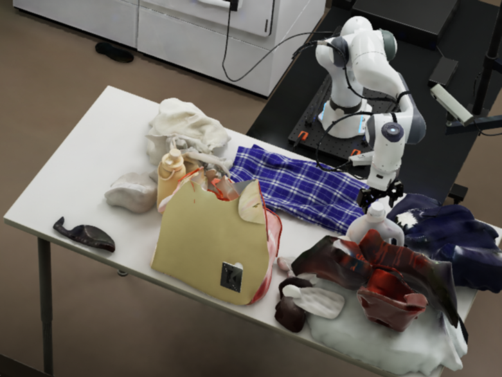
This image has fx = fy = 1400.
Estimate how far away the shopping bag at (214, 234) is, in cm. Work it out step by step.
Actual span ~ 38.8 cm
Endpoints: (161, 222), (278, 249)
Span in the image = sqrt((278 - 161)**2 + (249 - 222)**2) = 120 px
Depth = focal length * actual span / span in the image = 1400 * 38.8 / 120 = 452.7 cm
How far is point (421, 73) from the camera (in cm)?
541.7
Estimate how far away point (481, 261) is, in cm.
448.0
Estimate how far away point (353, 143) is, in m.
5.094
